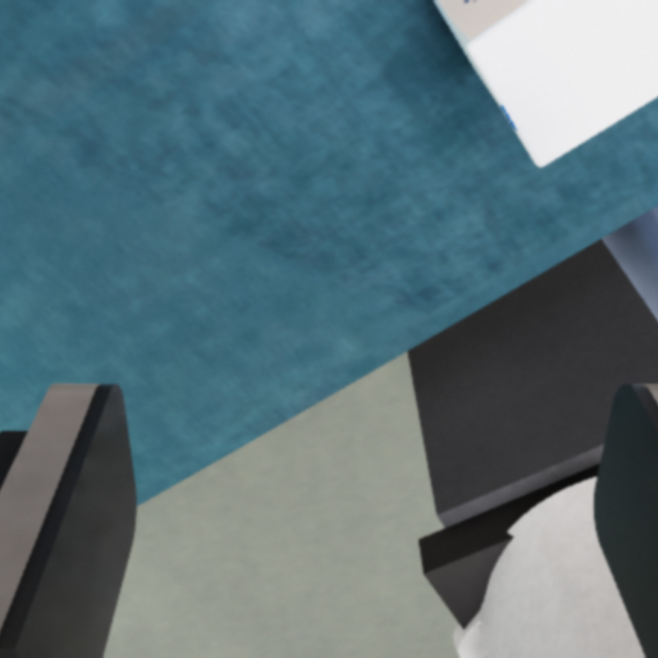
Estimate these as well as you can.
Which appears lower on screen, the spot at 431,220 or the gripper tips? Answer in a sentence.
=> The gripper tips are lower in the photo.
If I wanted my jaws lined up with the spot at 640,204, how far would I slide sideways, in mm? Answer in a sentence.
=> The left/right gap between the gripper fingers and the spot at 640,204 measures 126 mm right.
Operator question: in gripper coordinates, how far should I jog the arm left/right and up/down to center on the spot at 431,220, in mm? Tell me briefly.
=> Shift 42 mm right and 80 mm down.
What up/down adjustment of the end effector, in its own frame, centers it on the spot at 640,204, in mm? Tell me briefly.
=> Go 74 mm down.
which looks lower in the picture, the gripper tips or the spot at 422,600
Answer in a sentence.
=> In the picture, the spot at 422,600 appears lower than the gripper tips.
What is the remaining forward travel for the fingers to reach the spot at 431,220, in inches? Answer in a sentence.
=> Depth-wise, along the approach, the spot at 431,220 lies in front of the fingers by 9.8 in.
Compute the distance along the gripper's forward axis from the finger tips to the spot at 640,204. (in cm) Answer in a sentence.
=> The approach-axis offset between the TCP and the spot at 640,204 is 25.2 cm.
